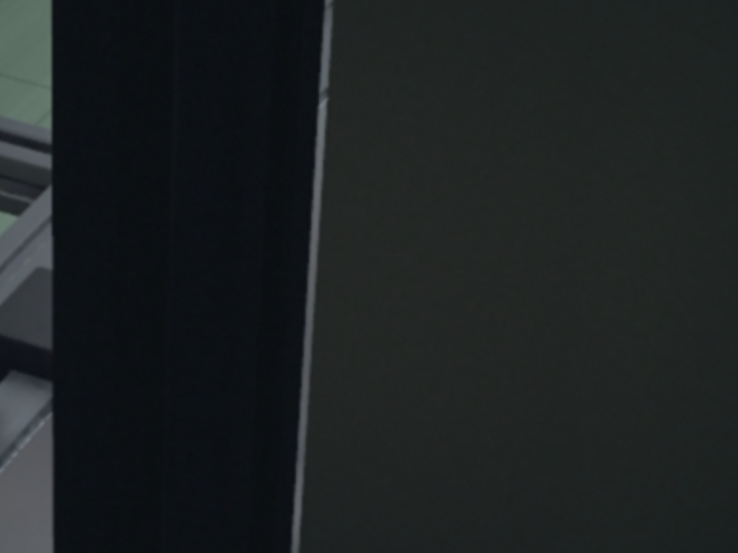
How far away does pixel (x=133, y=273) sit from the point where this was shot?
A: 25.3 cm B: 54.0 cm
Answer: B: 54.0 cm
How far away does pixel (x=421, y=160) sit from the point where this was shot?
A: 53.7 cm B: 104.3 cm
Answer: A: 53.7 cm
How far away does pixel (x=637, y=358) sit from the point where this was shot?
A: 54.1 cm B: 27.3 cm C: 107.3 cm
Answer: A: 54.1 cm
